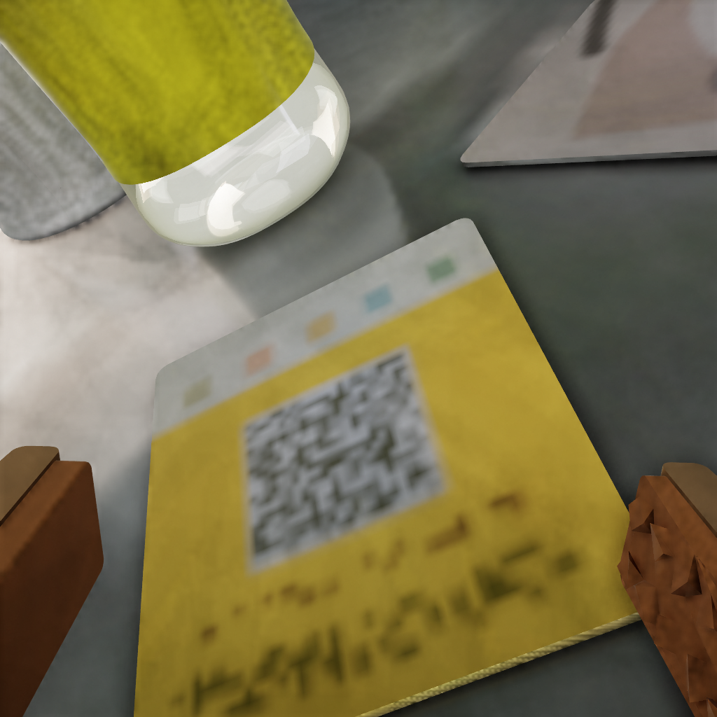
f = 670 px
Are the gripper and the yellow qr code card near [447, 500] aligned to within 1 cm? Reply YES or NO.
NO

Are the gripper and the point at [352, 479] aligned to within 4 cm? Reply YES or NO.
YES

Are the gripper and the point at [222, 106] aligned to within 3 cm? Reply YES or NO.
NO

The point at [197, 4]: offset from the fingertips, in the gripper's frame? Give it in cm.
3.2 to the left, then 5.5 up, then 9.3 forward

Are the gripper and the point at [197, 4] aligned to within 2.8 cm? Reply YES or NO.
NO

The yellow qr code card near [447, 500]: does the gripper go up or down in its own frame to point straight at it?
down

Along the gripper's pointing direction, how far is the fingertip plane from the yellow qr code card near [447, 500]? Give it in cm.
3.0

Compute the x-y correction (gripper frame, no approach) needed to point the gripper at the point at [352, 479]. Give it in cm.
0.1 to the left, then 2.0 down

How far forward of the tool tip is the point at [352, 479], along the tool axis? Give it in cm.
4.0

